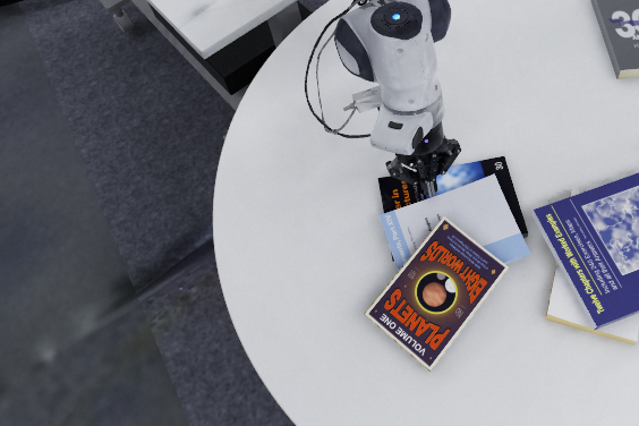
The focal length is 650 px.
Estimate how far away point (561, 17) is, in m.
1.349
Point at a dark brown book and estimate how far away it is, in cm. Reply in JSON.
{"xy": [450, 277], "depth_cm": 100.2}
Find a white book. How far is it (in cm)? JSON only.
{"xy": [557, 308], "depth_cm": 98.0}
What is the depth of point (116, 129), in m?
2.214
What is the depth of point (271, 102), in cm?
128.7
